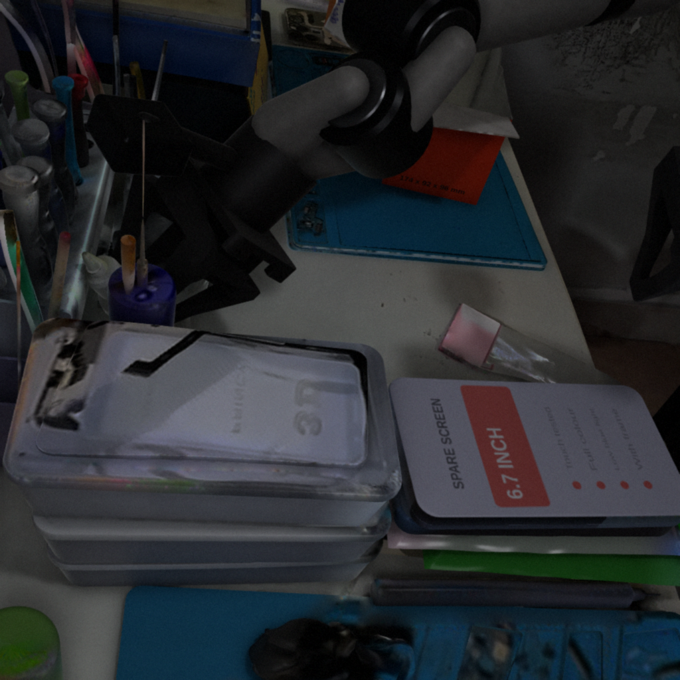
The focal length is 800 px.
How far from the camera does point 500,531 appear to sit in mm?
433

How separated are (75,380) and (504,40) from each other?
1.062 feet

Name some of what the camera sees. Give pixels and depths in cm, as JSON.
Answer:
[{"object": "blue tool holder", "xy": [148, 284], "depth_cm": 43.2}, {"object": "white rectangular panel", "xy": [246, 409], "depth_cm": 39.8}]

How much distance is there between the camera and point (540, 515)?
0.419 meters

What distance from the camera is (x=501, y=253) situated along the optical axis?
0.711 meters

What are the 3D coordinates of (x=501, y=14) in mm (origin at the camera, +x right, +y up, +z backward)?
(95, 192, -468)

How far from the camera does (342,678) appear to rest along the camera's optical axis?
41.9 cm

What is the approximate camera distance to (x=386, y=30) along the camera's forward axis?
439mm

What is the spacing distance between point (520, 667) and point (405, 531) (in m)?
0.112

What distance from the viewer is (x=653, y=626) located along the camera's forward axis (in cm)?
49.0

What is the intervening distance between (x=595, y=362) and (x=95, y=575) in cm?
157.3

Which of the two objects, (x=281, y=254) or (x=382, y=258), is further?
(x=382, y=258)

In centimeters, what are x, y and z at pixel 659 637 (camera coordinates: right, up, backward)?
(19.7, -18.3, -48.9)

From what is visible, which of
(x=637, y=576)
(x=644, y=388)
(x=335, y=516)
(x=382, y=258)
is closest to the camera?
(x=335, y=516)

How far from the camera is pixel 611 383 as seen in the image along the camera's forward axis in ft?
2.069

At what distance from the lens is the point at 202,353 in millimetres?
417

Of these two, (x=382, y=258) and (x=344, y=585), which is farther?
(x=382, y=258)

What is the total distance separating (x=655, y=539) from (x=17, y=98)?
0.455m
